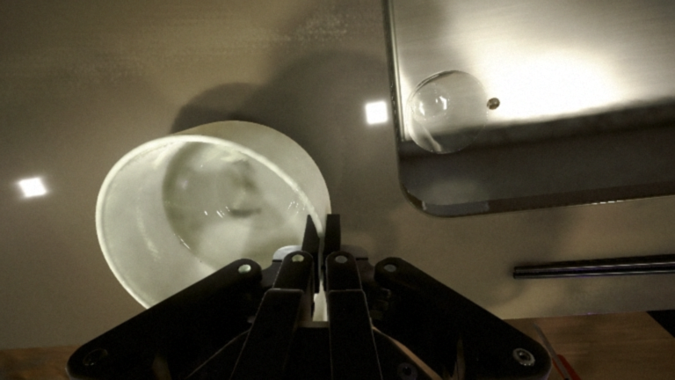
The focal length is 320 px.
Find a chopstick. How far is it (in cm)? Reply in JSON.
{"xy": [531, 268], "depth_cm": 22.7}
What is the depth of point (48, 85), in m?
0.210
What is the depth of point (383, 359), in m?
0.086
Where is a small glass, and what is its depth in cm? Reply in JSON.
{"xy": [440, 124], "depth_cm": 35.8}
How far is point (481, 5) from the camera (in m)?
0.331
